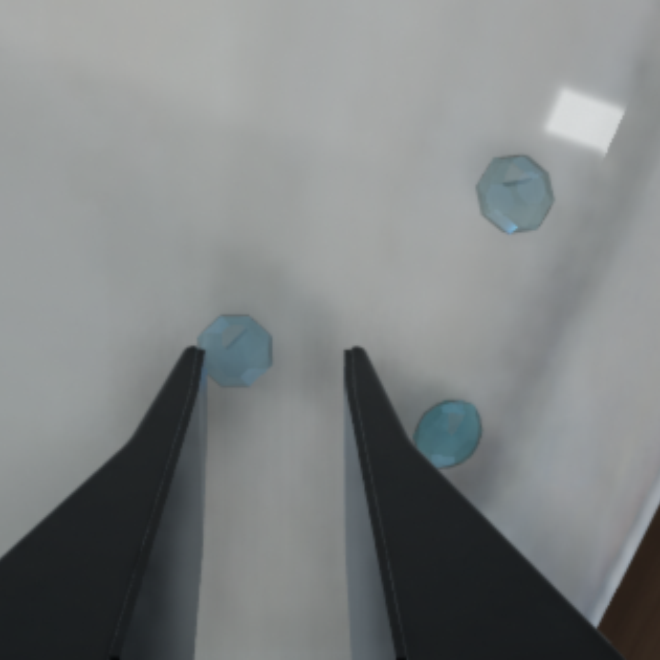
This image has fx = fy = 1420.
How far off is the blue clear bead located at (x=229, y=350) from whoever took this picture?
[A] 284 mm [B] 198 mm
Answer: B
How far is the spot at pixel (x=300, y=371) from where the picture was taken?
[A] 72 mm [B] 209 mm [C] 356 mm [D] 123 mm
Answer: B
Depth of the spot at pixel (x=59, y=522) from the viewer?
[A] 50 mm [B] 89 mm [C] 157 mm [D] 279 mm
Answer: C
